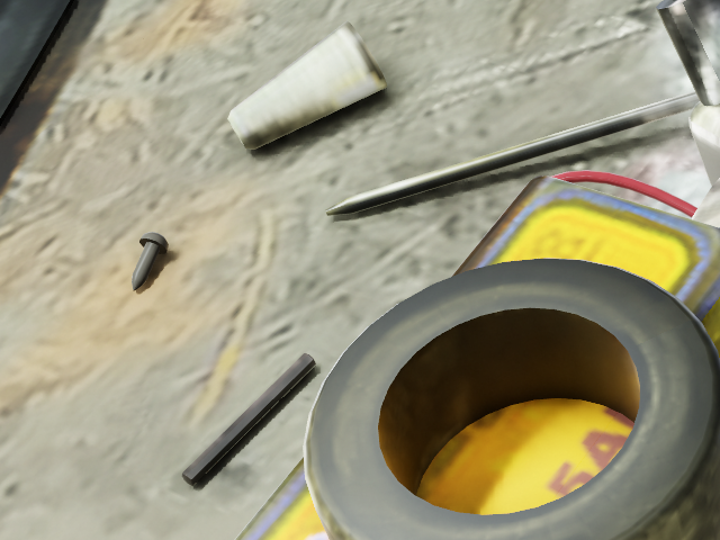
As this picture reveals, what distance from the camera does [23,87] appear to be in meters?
0.614

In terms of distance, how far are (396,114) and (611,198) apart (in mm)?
240

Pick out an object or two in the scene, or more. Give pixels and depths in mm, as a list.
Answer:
- small fastener (152, 248): 545 mm
- screwdriver (667, 109): 525 mm

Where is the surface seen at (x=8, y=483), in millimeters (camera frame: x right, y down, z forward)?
(-82, 49, 510)

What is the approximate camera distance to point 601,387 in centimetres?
29.7

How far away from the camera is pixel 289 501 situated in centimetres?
30.3

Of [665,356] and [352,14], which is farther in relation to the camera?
[352,14]

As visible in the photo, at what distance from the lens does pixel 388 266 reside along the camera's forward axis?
0.526 m

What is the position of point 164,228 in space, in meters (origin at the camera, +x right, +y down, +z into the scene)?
(-0.049, -0.010, 0.558)

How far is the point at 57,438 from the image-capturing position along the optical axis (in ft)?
1.692

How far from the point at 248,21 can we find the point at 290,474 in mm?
318

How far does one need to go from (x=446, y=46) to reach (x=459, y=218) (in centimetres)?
6.6

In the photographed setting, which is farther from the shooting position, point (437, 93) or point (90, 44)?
point (90, 44)

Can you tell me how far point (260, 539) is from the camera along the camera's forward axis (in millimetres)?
300

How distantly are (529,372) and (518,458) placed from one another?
0.012 m

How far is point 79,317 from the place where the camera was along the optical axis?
21.38 inches

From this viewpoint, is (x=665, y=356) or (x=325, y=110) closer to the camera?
(x=665, y=356)

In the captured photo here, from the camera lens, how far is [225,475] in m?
0.494
